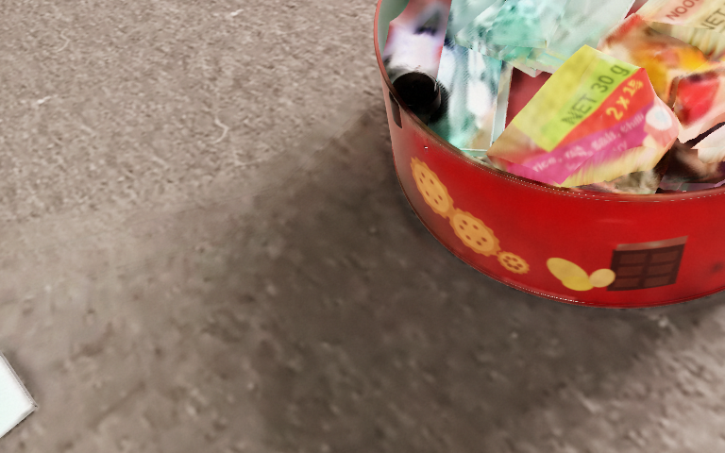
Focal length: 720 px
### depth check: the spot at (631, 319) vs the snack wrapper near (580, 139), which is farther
The spot at (631, 319).

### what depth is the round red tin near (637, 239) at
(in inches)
11.8 inches from the camera.

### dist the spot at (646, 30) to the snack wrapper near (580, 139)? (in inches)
Straight line: 3.3 inches.

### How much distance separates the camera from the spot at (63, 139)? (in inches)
Maybe 18.9 inches.

